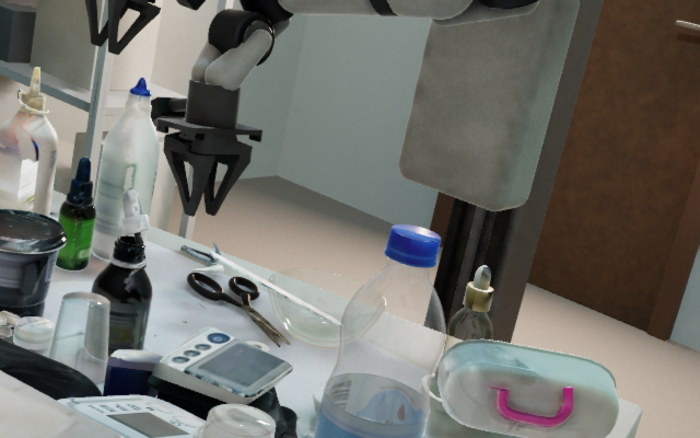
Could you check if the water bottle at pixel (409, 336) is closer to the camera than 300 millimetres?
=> no
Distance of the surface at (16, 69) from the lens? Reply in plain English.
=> Roughly 2968 millimetres.
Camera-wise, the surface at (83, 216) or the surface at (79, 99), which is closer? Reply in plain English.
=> The surface at (83, 216) sits closer.
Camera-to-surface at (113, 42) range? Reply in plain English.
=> I'd estimate 1307 millimetres.
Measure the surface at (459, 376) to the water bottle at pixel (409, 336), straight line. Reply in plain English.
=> About 178 millimetres, straight-line.
